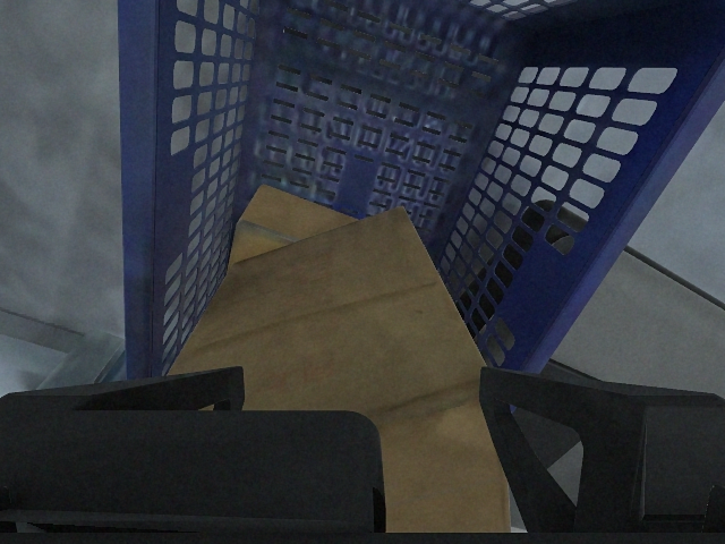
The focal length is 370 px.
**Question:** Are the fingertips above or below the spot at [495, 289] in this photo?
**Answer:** The fingertips appear below the spot at [495, 289] in the photo.

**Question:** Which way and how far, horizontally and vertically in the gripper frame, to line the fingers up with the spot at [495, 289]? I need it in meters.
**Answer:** It's 0.176 m right and 0.046 m down.

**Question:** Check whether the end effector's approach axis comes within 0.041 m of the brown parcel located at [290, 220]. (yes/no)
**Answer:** no

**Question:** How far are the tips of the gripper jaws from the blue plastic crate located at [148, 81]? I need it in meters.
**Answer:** Looks like 0.195 m.

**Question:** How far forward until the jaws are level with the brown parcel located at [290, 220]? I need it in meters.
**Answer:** 0.290 m.

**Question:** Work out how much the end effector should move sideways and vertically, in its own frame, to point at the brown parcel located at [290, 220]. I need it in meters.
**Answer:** It's 0.081 m left and 0.047 m up.

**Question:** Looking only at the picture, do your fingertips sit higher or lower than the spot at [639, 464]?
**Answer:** In the picture, the fingertips appear higher than the spot at [639, 464].

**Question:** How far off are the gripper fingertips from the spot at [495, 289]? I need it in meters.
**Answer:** Looks like 0.387 m.

